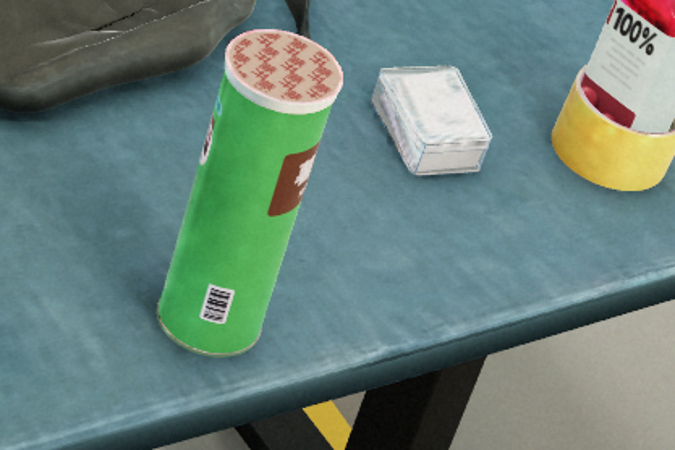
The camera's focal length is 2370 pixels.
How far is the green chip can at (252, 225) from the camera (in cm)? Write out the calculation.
Actual span ≈ 6.4 cm
Opposite edges: (187, 205), (289, 236)
Span in pixels = √((289 − 187)² + (236 − 205)²) = 107 px
Distance = focal length × actual span / span in pixels = 2370 × 6.4 / 107 = 141.8 cm
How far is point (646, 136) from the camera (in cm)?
167.8
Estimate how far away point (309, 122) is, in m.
1.37
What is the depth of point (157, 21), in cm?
165.3
